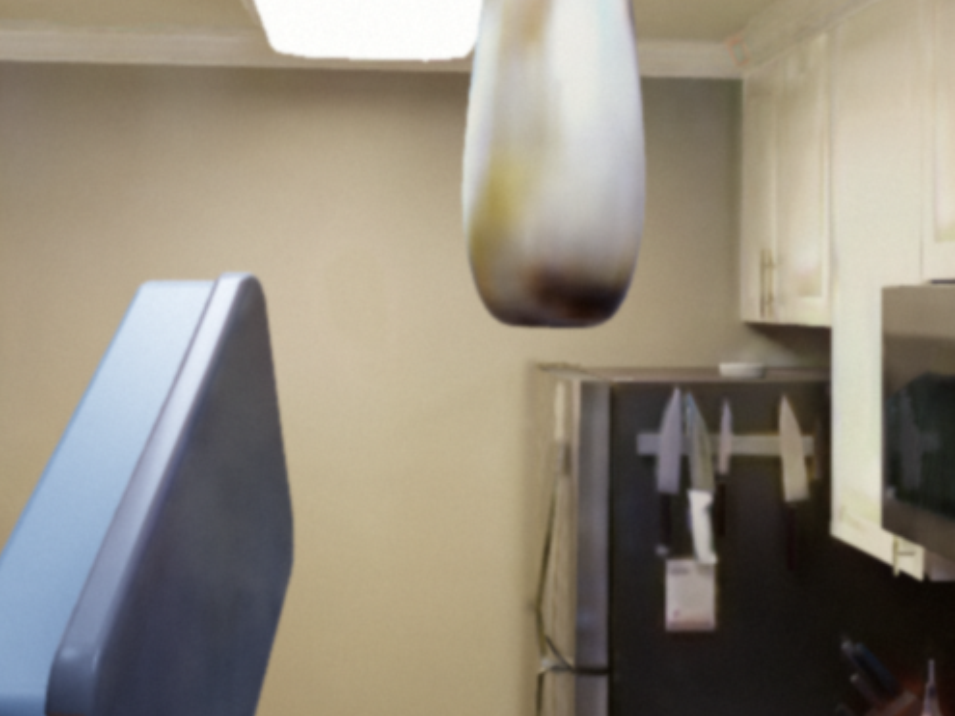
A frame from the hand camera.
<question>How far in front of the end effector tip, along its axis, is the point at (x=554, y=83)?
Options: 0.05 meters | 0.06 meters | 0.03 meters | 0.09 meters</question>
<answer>0.05 meters</answer>
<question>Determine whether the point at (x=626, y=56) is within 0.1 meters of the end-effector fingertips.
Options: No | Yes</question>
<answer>Yes</answer>
